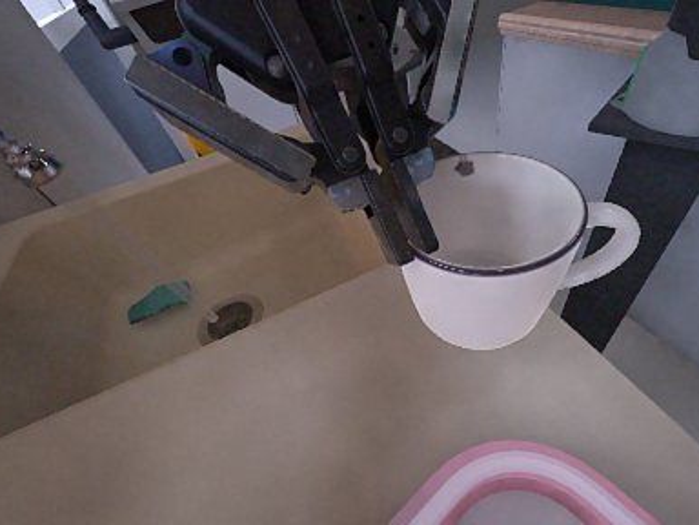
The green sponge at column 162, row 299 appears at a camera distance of 57.6 cm.
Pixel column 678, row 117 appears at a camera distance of 35.3 cm.
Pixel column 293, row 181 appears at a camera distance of 11.9 cm.
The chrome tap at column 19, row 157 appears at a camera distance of 33.0 cm.
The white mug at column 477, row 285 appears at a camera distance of 11.8 cm.
